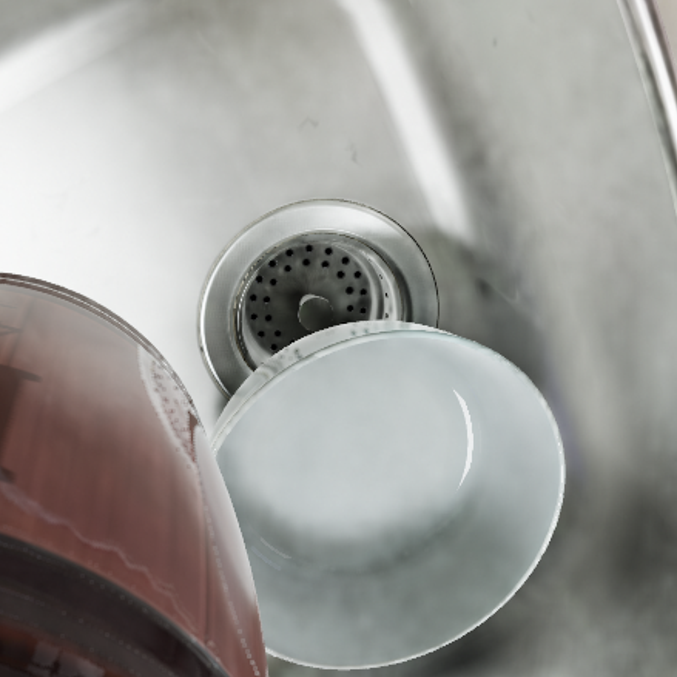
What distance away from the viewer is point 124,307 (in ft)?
1.18

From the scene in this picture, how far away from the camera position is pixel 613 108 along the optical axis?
24.7 cm

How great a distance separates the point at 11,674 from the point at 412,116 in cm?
33.2

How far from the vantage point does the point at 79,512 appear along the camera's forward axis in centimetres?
7.4

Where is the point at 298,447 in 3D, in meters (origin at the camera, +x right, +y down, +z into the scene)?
(-0.020, 0.055, 0.401)

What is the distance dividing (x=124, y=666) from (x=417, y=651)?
1.160 feet

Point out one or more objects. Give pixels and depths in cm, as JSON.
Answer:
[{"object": "bowl", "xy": [398, 431], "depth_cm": 41.0}]

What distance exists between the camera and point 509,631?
426mm

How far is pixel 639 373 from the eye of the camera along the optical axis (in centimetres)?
32.1

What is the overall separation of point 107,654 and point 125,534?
0.02 metres

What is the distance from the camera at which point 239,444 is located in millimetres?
392

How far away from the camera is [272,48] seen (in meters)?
0.33

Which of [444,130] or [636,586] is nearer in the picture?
[444,130]

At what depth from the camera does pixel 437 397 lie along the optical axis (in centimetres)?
41.0

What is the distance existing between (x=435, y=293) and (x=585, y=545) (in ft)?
0.54

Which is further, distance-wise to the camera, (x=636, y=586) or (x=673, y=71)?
(x=636, y=586)

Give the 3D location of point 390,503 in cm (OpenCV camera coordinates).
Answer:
(2.9, 8.7, 42.4)

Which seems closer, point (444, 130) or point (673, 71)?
point (673, 71)
